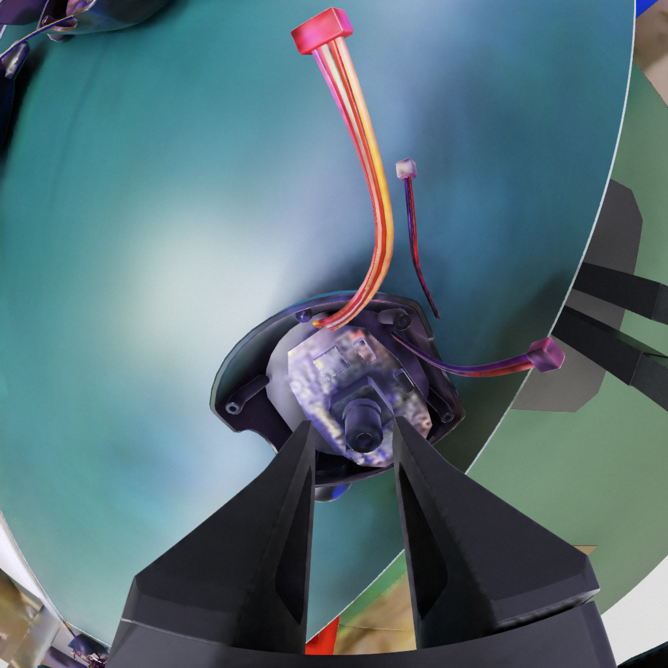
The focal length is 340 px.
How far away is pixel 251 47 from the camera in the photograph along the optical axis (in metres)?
0.11

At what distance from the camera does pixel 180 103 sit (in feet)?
0.38

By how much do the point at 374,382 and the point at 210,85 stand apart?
143mm

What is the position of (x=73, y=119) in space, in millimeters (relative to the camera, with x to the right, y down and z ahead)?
(-136, -112, 114)

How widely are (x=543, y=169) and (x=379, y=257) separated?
113 millimetres

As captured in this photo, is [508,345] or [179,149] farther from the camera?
[508,345]

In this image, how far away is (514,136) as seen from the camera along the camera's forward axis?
11.7cm

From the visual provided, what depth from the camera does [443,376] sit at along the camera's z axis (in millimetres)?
122

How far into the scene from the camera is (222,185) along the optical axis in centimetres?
12.8

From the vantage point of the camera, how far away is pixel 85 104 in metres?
0.11

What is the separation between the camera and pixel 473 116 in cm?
11.5

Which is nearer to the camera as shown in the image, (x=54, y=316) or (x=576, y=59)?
(x=576, y=59)

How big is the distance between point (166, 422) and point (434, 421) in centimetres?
13.9

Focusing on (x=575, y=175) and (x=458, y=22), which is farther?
(x=575, y=175)

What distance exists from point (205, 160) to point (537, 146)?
0.481 feet

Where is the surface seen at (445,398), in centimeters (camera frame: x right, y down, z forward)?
(4.5, 2.6, 13.0)

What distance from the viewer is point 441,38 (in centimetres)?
10.3
